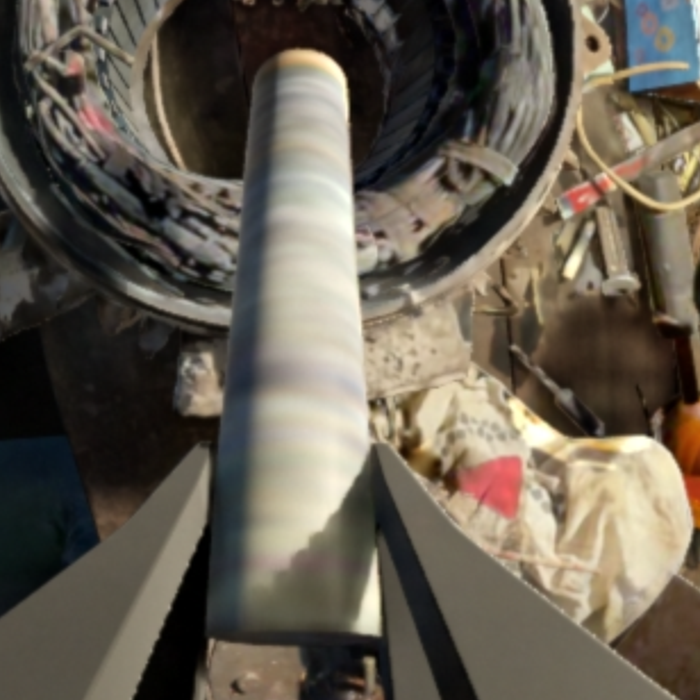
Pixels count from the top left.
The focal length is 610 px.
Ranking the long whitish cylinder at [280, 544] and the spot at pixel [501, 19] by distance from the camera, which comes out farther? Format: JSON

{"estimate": "spot at pixel [501, 19]"}

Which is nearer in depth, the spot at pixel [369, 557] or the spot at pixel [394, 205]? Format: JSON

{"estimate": "spot at pixel [369, 557]"}

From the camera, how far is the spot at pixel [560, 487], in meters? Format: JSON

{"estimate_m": 0.318}

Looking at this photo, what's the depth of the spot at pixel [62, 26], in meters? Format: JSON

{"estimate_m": 0.195}

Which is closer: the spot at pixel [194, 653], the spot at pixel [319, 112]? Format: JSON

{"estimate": "spot at pixel [194, 653]"}

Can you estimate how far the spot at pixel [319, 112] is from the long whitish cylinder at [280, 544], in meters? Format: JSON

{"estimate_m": 0.108}

